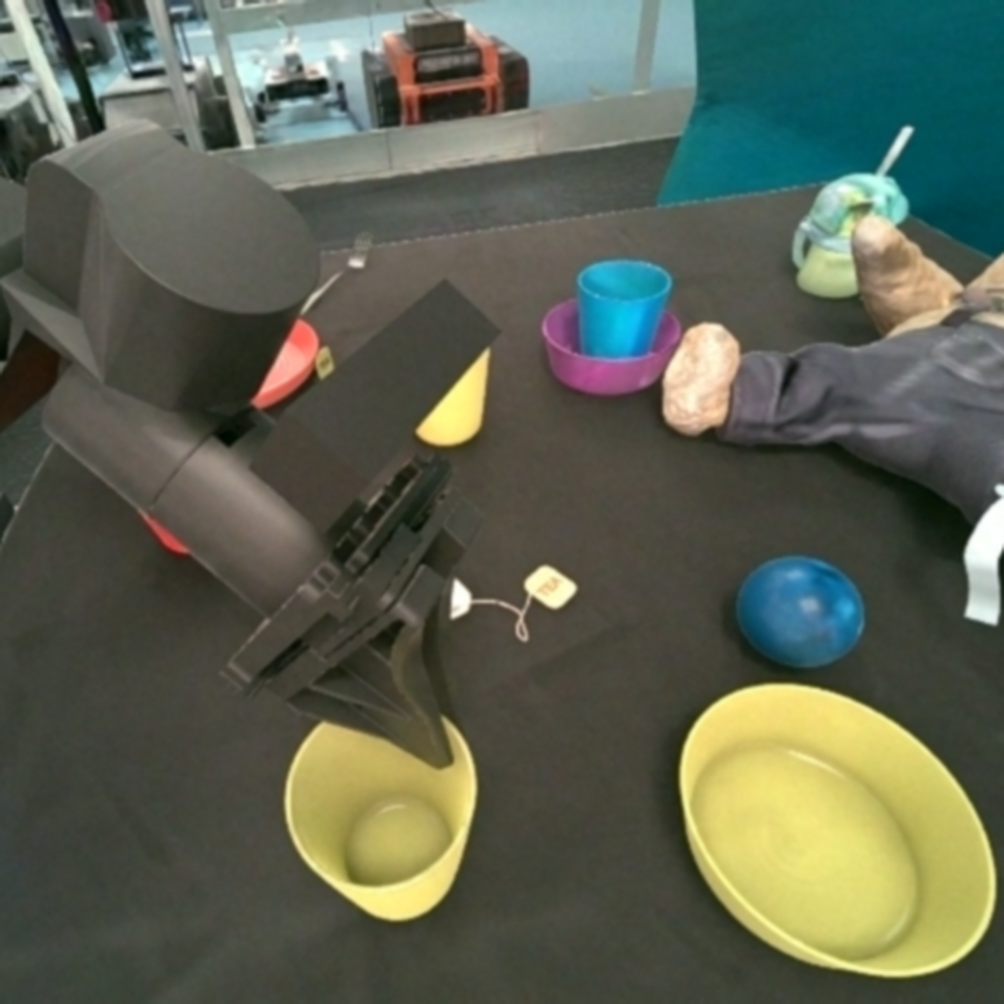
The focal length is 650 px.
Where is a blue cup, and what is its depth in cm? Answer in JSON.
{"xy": [620, 289], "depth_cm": 59.2}
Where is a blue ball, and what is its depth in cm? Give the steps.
Location: (802, 622)
Edge pixels: (800, 556), (800, 667)
Size in pixels = 667 - 556 = 111 px
Physical size ≈ 6.0 cm
Distance from the camera = focal length × physical size / size in pixels = 650 × 6.0 / 111 = 35.1 cm
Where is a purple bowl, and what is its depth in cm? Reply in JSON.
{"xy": [613, 373], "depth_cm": 55.2}
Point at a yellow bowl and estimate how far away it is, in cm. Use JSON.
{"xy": [793, 820], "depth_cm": 31.6}
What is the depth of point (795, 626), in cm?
34.2
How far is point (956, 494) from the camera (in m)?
0.399
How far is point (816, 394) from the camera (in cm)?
46.5
